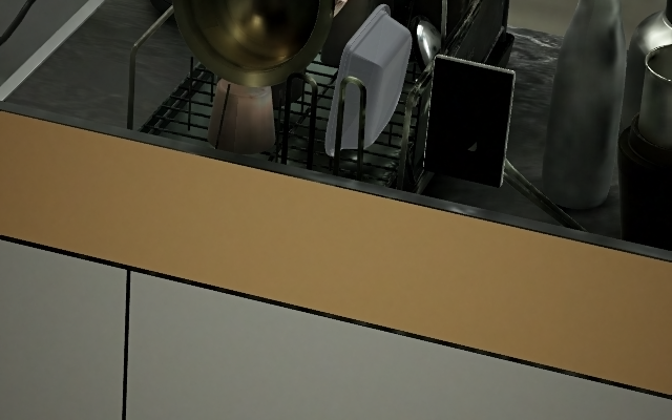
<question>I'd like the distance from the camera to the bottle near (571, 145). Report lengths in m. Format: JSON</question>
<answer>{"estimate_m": 2.51}</answer>
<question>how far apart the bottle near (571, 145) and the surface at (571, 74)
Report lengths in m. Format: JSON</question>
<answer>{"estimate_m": 0.08}</answer>
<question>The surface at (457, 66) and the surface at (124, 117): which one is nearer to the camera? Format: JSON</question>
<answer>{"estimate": "surface at (457, 66)"}</answer>
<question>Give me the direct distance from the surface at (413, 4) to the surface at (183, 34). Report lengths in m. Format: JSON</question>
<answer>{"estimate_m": 0.24}</answer>
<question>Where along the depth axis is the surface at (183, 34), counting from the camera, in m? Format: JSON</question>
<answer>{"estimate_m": 2.49}</answer>
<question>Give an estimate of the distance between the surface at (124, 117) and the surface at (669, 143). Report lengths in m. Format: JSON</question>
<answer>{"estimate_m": 0.59}</answer>
